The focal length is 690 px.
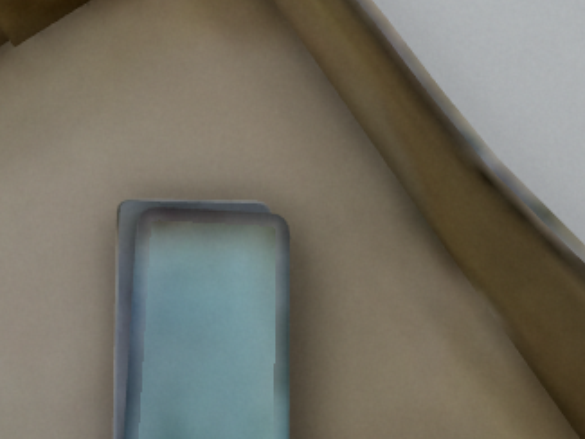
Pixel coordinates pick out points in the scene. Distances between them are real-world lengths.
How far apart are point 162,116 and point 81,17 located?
4.2 centimetres

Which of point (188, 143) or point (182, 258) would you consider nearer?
point (182, 258)

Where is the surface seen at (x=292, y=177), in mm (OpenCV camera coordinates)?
(0, -13, 215)

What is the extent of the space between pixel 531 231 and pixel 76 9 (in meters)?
0.15

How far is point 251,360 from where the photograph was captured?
0.17 metres

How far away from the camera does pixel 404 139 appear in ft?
0.63

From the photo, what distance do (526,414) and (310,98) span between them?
0.11 meters

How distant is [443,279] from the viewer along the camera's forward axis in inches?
8.51

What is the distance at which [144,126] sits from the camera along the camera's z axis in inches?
8.33

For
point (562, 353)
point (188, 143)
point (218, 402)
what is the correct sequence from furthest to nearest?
point (188, 143) > point (562, 353) > point (218, 402)

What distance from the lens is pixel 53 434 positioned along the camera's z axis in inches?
7.66

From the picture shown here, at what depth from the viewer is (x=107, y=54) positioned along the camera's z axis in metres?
0.21

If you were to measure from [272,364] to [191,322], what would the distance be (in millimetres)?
23

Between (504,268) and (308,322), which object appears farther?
(308,322)

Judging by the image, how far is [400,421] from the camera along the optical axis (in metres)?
0.21

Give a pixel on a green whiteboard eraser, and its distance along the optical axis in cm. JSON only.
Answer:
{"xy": [180, 389], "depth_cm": 17.0}

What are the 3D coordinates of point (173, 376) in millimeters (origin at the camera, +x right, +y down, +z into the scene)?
(-30, 39, 170)

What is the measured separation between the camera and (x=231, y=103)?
21.6 centimetres
